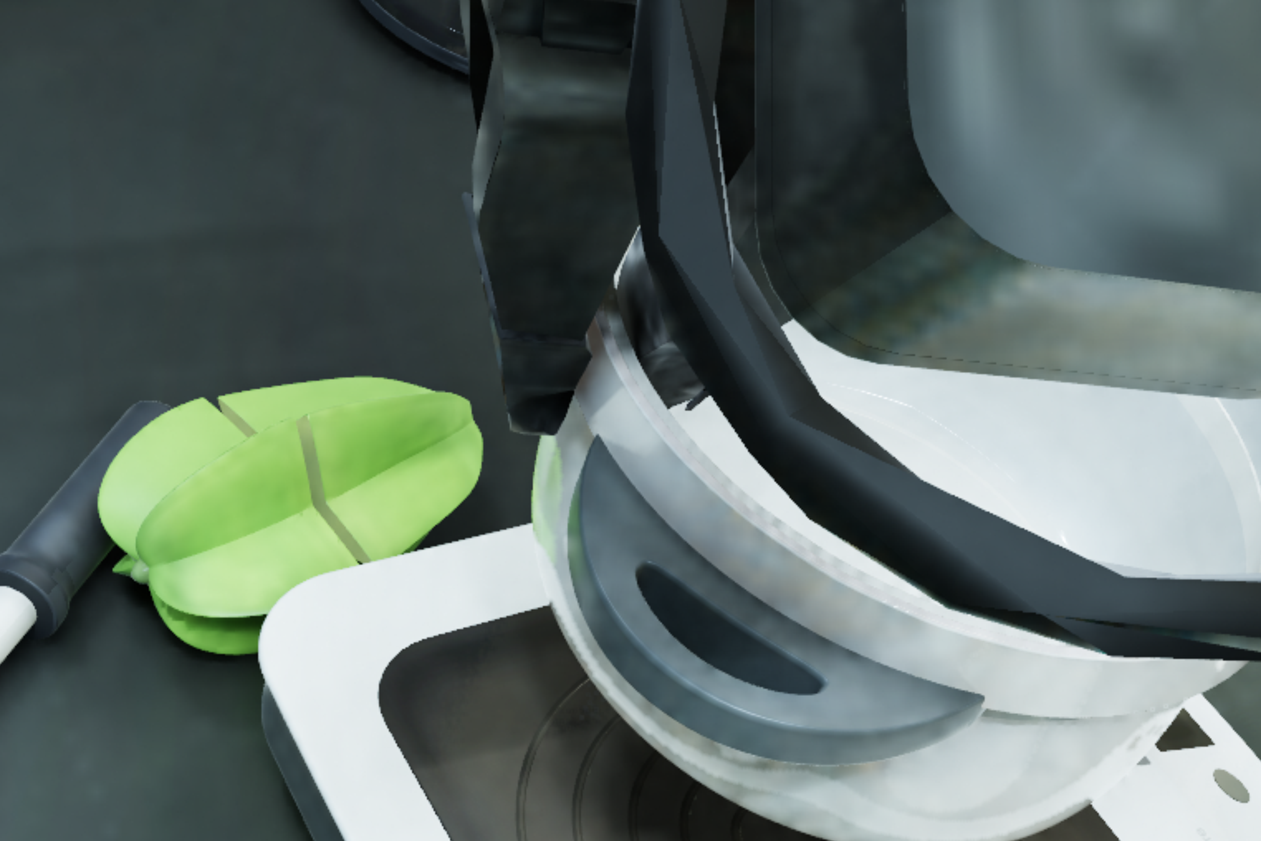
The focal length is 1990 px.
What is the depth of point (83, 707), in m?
0.359
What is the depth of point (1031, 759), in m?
0.267
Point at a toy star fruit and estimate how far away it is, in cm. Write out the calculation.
Location: (202, 497)
Edges: (149, 584), (302, 451)
Apparent size = √((302 − 149)² + (584 − 451)²) = 203 px
Real size ≈ 3.6 cm
Distance from the camera = focal length × real size ÷ apparent size = 1990 × 3.6 ÷ 203 = 35.3 cm
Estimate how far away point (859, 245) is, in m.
0.122
